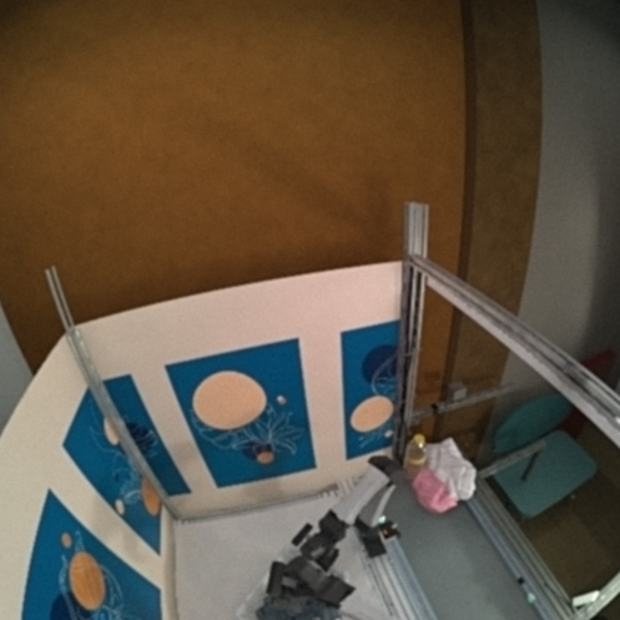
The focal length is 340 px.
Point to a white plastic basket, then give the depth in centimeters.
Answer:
[243,606], 77.5 centimeters

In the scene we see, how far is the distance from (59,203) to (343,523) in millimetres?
1209

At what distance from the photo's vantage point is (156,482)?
43.54 inches

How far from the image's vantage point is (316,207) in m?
0.96

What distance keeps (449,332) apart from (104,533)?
138.1cm

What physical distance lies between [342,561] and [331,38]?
5.536ft

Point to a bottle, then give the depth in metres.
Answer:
[418, 459], 1.205 metres

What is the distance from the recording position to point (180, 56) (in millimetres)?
687

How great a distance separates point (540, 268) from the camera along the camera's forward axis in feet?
4.14

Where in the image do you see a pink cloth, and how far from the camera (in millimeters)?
[429,498], 1141 millimeters

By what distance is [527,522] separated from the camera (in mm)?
1583

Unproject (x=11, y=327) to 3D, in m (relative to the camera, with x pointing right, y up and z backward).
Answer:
(-1.014, -0.032, -0.850)

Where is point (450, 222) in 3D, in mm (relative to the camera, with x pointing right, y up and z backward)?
(476, 306, -1075)

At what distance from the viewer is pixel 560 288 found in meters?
1.35

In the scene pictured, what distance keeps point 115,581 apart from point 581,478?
2.26 m

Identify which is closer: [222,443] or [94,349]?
[94,349]

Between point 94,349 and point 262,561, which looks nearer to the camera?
point 94,349

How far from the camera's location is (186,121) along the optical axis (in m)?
0.77

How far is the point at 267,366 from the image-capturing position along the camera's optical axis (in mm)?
1018
